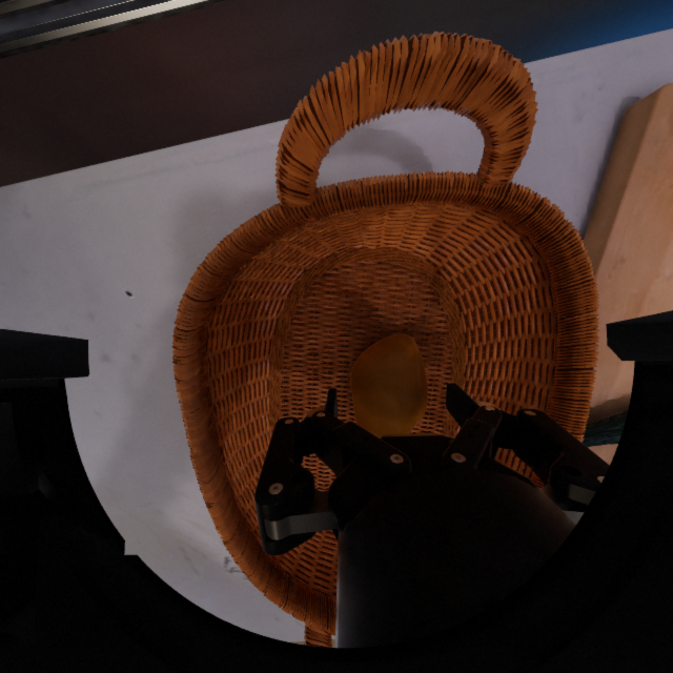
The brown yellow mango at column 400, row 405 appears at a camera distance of 17.4 cm.
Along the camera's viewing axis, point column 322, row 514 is 9.6 cm out.
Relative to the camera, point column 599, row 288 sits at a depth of 19.4 cm.
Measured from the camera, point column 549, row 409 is 17.8 cm away.
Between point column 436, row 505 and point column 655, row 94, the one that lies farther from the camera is point column 655, row 94.
